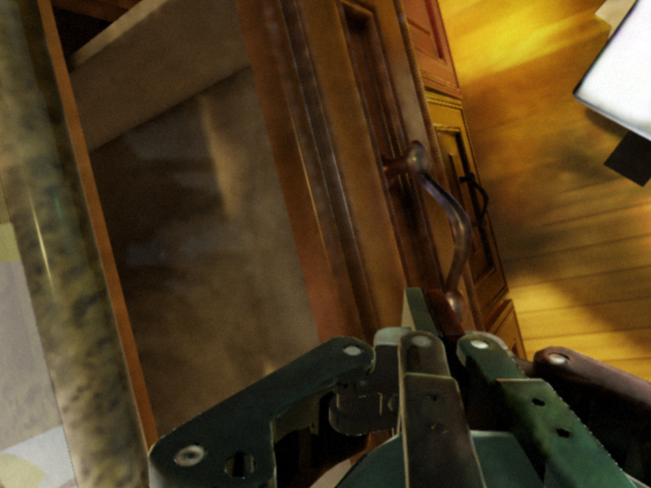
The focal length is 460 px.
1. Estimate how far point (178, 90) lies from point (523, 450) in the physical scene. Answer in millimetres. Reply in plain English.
distance from point (523, 450) to point (178, 90) is roughly 347mm
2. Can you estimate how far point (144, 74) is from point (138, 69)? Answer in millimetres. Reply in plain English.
As the crow flies, point (138, 69) to point (144, 74) is 9mm.
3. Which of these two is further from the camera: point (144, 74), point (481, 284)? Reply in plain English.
Of point (144, 74) and point (481, 284), the one farther from the camera is point (481, 284).
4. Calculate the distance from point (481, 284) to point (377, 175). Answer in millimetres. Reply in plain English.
Point (377, 175) lies at a distance from point (481, 284) of about 569mm.
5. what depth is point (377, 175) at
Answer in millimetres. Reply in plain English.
The z-distance from the camera to point (377, 175) is 214mm.
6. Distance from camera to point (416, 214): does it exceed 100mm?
Yes.
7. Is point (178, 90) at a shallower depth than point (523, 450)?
No.
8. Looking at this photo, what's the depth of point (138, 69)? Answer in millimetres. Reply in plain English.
Measured from the camera, point (138, 69) is 304mm away.
